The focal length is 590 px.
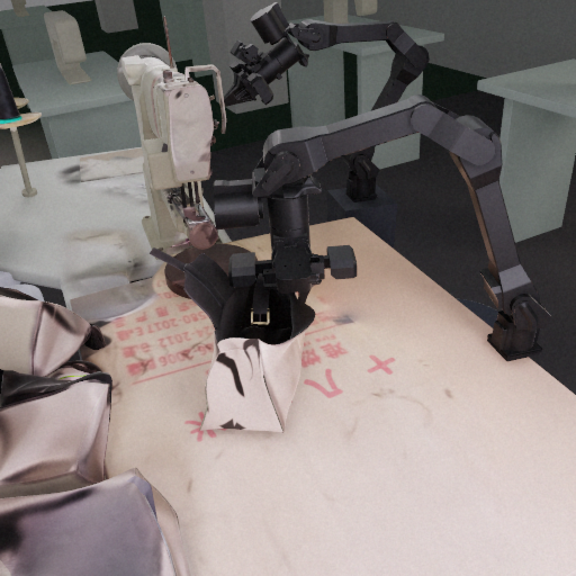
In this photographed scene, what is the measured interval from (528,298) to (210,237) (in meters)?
0.571

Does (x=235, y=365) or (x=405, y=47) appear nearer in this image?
(x=235, y=365)

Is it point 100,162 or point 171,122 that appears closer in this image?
point 171,122

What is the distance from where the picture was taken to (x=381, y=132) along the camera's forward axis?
2.498 ft

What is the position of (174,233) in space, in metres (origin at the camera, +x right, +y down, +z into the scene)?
(-0.261, -0.126, 1.362)

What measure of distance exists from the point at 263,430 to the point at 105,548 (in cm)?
28.3

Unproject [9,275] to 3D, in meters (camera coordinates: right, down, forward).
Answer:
(-0.625, -0.029, 1.326)

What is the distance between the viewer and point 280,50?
129.2 cm

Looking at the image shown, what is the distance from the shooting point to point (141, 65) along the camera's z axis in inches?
47.53

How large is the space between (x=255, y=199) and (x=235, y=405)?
0.925 ft

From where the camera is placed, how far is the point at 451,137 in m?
0.752

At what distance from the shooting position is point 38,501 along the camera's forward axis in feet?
2.053

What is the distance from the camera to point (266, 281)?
34.17 inches

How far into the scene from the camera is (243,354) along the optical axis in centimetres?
76.8

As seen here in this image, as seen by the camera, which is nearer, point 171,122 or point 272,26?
point 171,122

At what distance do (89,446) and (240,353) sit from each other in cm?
21.6

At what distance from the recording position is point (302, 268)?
2.637ft
